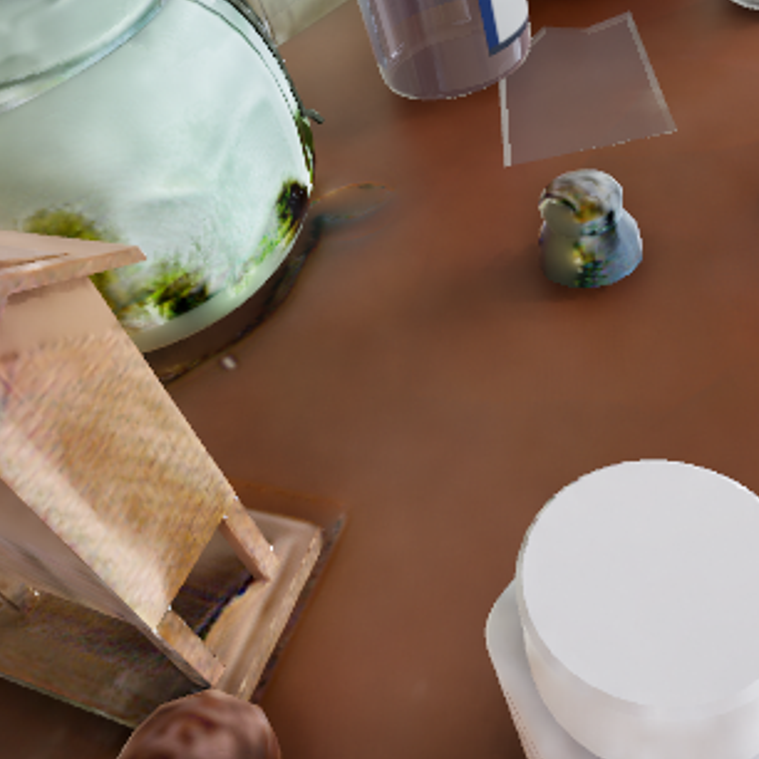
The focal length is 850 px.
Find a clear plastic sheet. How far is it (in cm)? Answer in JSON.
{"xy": [601, 88], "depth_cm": 30.9}
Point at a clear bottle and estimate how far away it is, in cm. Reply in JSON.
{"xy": [460, 6], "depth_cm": 30.3}
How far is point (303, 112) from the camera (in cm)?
27.5
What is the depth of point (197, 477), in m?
0.162
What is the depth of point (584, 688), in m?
0.097
